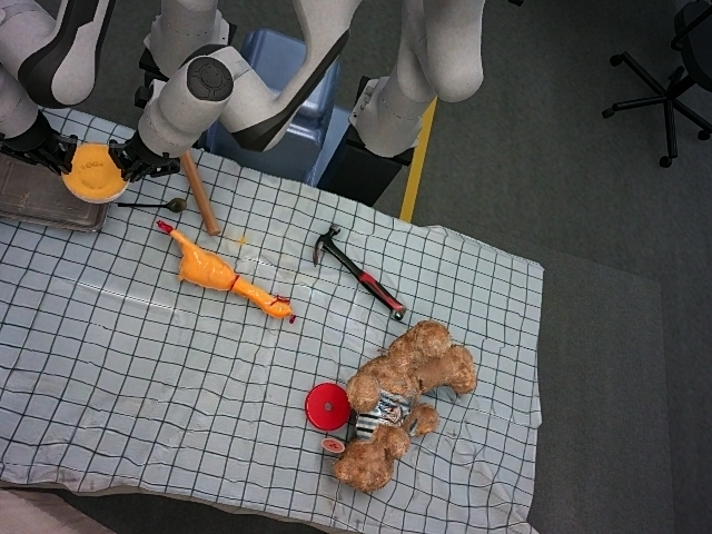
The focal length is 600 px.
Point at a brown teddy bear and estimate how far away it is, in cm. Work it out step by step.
Pixel: (417, 374)
Edge pixels: (336, 466), (451, 341)
Size in pixels = √((451 − 336)² + (466 − 341)²) = 170 px
Physical size ≈ 31.9 cm
Depth = focal length × physical size ÷ size in pixels = 600 × 31.9 ÷ 170 = 112.6 cm
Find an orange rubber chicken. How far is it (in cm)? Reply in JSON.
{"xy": [213, 275], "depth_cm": 119.1}
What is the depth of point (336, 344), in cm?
128.6
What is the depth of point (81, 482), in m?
1.050
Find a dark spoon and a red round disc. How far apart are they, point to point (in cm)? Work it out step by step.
Dark spoon: at (180, 204), depth ≈ 128.0 cm
Red round disc: at (339, 405), depth ≈ 122.6 cm
Offset in the image plane ≈ 53.6 cm
Depth offset = 128.0 − 122.6 = 5.4 cm
Distance = √(offset in the image plane² + depth offset²) = √(53.6² + 5.4²) = 53.9 cm
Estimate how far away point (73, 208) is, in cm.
120.9
